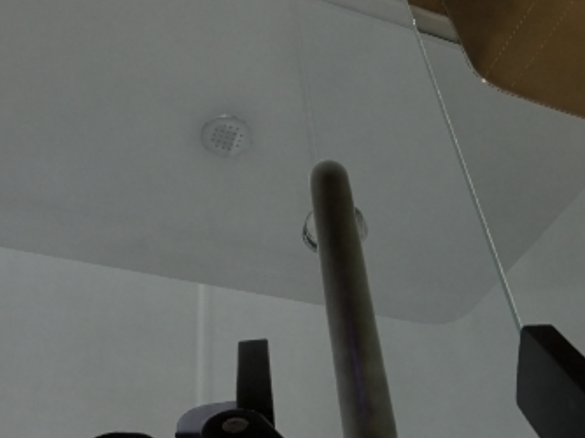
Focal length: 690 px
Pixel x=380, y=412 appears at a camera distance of 23cm.
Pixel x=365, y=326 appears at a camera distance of 26cm.
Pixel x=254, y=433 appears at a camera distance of 11cm.
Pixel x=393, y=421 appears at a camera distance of 23cm.
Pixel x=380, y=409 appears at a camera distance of 23cm.
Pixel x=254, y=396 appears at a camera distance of 13cm.
